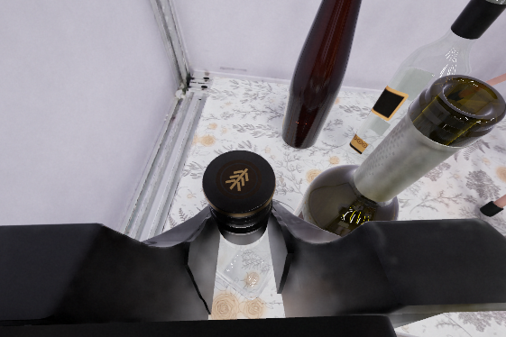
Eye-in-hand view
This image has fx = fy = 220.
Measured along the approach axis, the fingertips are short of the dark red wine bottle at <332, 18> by 22cm.
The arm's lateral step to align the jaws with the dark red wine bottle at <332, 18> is 10cm right.
